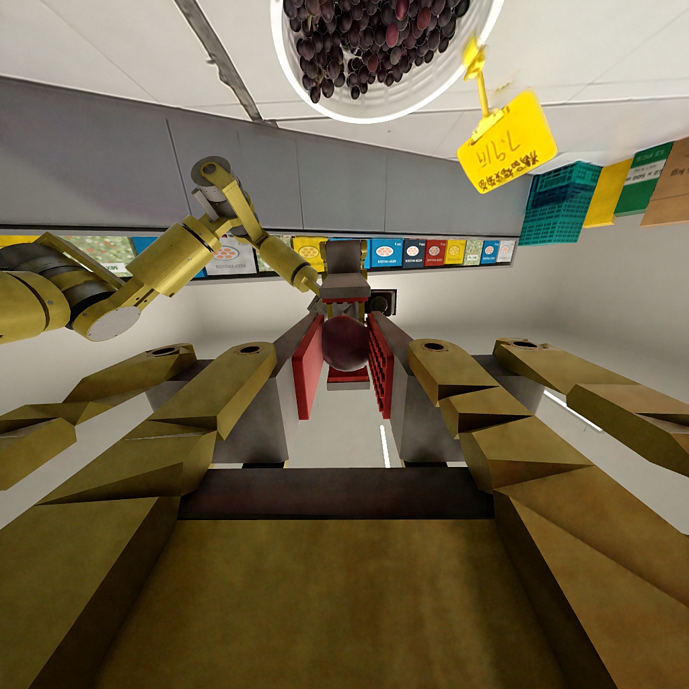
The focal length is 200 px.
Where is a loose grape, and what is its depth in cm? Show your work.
Position in the image: (348, 344)
Endpoints: (345, 315), (345, 371)
Apparent size = 371 - 315 = 56 px
Real size ≈ 2.6 cm
Depth = focal length * real size / apparent size = 200 * 2.6 / 56 = 9.3 cm
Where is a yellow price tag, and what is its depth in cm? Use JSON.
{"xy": [515, 135], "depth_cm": 46.4}
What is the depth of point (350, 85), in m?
0.555
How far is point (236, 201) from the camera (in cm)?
38.8
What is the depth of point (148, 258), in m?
0.371
